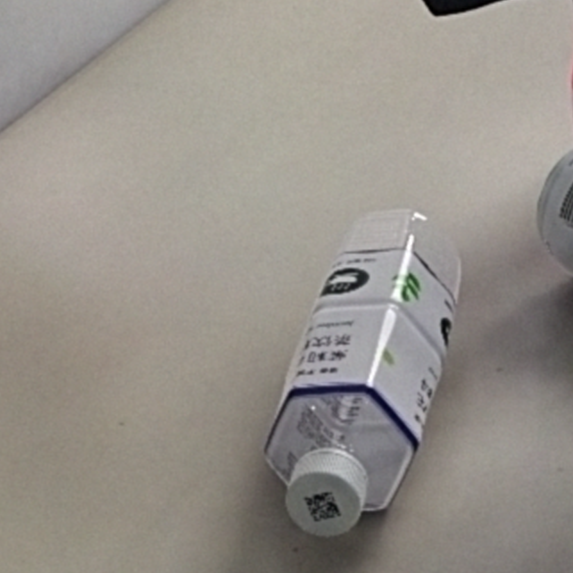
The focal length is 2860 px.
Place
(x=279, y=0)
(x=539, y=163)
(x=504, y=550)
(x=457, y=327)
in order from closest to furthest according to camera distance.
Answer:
(x=504, y=550), (x=457, y=327), (x=539, y=163), (x=279, y=0)

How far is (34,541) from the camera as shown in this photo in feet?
3.941

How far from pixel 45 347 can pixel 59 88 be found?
1.033 feet

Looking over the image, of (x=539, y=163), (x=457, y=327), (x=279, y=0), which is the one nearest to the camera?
(x=457, y=327)

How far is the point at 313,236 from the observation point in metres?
1.430

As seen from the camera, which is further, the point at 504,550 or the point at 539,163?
the point at 539,163

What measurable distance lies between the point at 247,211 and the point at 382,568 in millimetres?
359

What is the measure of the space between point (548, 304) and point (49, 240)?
0.280 m

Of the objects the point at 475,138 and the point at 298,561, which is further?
the point at 475,138

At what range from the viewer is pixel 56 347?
1358 mm

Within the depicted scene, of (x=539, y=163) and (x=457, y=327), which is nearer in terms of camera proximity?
(x=457, y=327)

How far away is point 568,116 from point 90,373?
1.100 ft

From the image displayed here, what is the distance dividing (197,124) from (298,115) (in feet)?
0.186

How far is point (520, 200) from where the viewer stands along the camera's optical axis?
4.712 feet

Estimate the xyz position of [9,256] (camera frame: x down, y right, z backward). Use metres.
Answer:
(-0.015, -0.140, -1.454)

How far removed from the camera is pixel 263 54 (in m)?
1.657

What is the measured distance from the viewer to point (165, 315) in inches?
54.08

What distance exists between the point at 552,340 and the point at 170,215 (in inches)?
10.21

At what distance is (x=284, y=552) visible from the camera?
1.168 meters

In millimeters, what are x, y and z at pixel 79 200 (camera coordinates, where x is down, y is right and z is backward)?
(-45, -109, -1505)

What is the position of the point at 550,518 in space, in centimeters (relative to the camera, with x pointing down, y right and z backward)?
(9.4, 10.7, -116.4)

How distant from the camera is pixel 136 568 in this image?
1172 millimetres

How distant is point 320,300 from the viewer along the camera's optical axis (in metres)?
1.232
